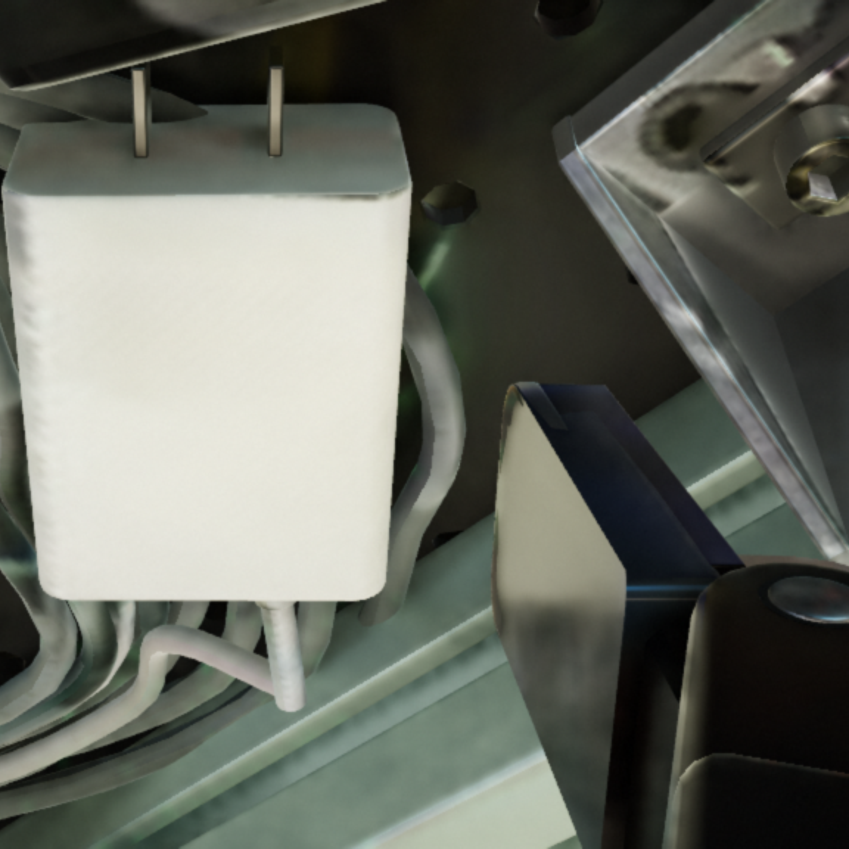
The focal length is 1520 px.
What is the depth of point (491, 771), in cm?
17.4
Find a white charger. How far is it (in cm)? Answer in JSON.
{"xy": [212, 397], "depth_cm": 14.9}
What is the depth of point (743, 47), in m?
0.144
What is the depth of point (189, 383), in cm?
14.8
